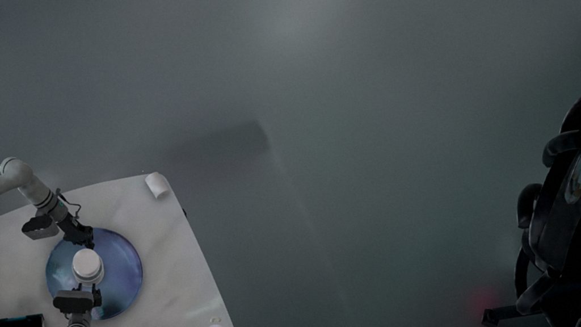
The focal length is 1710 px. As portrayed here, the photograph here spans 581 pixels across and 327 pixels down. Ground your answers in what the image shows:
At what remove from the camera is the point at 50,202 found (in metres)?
4.318

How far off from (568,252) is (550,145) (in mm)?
573

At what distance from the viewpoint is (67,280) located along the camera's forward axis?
176.20 inches

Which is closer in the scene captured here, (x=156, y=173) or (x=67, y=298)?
(x=67, y=298)

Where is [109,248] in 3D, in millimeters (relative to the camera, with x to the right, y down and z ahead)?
(-477, 223, 4509)

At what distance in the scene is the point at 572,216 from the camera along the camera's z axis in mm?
4581

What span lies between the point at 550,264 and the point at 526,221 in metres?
0.232

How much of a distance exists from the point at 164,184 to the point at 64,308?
0.504 meters

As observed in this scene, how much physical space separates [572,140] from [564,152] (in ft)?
0.341

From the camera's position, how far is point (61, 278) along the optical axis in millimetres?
4476

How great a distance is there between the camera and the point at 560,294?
4.799 meters

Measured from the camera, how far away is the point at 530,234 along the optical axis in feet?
14.136

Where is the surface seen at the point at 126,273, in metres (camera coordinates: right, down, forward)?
(-0.429, 0.289, 4.489)

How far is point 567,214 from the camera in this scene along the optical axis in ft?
14.887

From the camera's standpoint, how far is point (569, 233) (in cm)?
459.1

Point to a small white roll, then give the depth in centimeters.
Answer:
(160, 186), 453.8 centimeters
